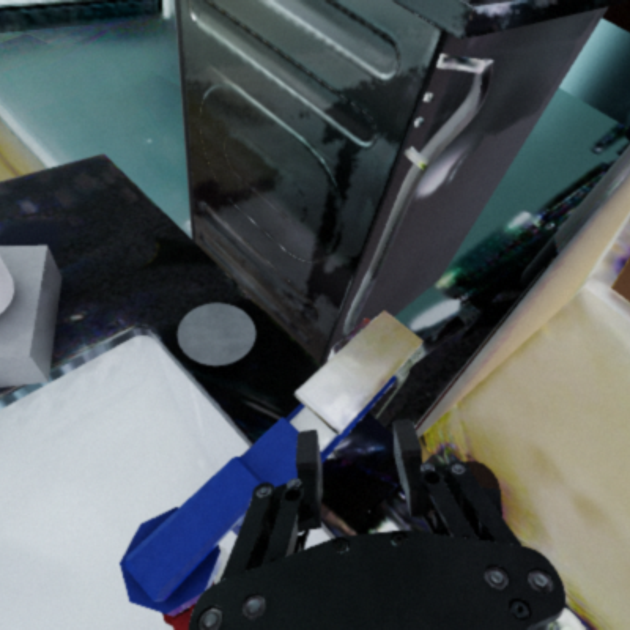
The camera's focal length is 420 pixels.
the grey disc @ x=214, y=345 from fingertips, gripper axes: left by 4.7 inches, then down by 3.0 inches, then forward by 9.6 inches
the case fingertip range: 13.5 inches
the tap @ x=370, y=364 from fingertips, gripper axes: right by 0.8 inches, then down by 1.1 inches, then forward by 4.5 inches
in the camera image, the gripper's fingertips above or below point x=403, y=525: above
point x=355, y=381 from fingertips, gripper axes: right by 0.3 inches, then down by 1.3 inches, then forward by 4.0 inches
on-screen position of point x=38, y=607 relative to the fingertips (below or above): below
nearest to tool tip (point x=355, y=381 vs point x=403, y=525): point x=355, y=381
